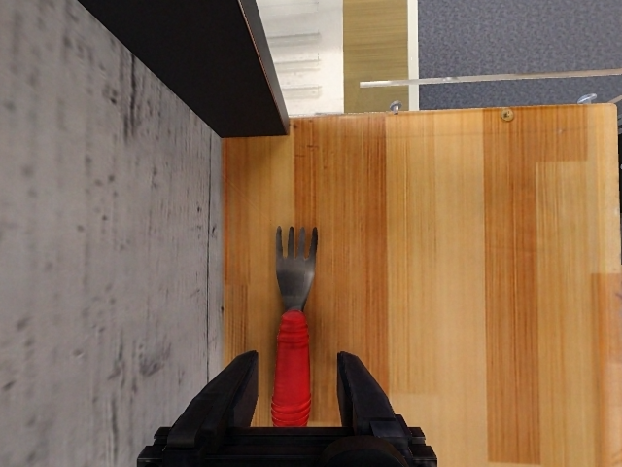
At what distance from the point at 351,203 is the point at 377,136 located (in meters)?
0.047

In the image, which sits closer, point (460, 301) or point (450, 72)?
point (460, 301)

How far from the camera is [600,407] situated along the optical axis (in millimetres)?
116

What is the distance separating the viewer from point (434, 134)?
0.406ft

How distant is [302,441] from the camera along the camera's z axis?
7.1 cm

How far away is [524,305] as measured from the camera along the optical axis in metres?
0.119

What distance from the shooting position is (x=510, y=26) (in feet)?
2.282

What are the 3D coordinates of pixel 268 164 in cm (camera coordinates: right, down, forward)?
(-2.8, -4.6, 13.0)

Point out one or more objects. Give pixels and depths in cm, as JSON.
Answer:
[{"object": "fork", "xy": [295, 336], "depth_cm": 11.4}]

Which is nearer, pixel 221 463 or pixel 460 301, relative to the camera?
pixel 221 463

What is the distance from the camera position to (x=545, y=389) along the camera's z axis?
11.8cm

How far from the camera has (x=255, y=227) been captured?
0.426ft

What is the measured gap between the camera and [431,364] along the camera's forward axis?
12.2 cm

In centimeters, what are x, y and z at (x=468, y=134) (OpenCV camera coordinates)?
(10.0, -6.3, 12.3)

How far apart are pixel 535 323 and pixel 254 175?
0.201 metres

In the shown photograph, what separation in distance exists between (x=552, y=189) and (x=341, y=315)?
0.153m

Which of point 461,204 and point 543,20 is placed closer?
point 461,204

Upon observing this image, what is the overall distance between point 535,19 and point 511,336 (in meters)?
1.213
